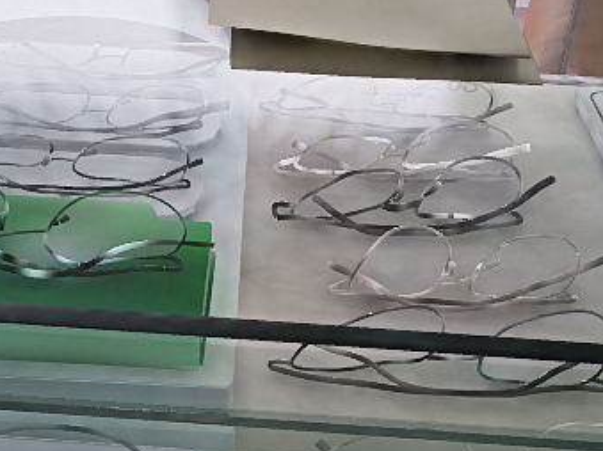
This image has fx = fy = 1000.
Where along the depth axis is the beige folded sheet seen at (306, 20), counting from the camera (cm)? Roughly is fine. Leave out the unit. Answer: 17
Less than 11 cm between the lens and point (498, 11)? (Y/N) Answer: N
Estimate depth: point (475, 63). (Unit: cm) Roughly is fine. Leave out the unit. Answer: 17
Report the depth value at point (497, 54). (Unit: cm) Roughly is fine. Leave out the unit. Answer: 16
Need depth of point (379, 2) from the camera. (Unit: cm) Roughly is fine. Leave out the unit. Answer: 17
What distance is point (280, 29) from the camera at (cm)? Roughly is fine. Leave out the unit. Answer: 16
